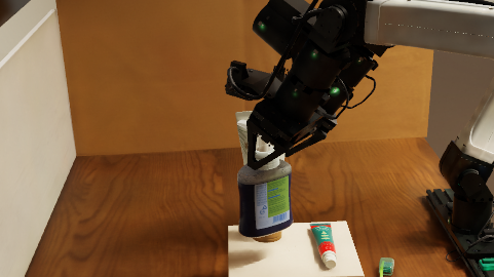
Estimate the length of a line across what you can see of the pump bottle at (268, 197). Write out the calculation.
True size ≈ 7.5 cm
Endpoints: (239, 199), (290, 197)
Size in pixels = √((290 − 239)² + (199 − 197)²) = 51 px
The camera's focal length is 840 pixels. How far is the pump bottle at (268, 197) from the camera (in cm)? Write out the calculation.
Depth = focal length × true size / size in pixels = 840 × 7.5 / 51 = 123.5 cm
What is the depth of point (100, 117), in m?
1.991
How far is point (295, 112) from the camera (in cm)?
109.3
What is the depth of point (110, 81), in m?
1.956
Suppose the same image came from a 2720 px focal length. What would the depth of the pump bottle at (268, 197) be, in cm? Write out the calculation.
Depth = focal length × true size / size in pixels = 2720 × 7.5 / 51 = 400.0 cm
